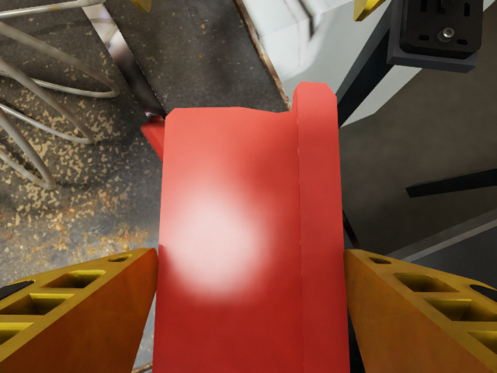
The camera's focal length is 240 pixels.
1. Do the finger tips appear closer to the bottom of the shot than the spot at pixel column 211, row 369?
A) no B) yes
A
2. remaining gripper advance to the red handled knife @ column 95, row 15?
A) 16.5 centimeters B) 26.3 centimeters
B
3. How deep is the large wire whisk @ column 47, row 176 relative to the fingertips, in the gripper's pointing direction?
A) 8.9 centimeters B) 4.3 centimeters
A
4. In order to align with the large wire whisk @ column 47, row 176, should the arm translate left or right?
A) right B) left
B
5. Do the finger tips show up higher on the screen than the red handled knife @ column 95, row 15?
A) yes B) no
B
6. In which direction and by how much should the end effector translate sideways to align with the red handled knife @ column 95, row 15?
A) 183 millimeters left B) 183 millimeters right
A
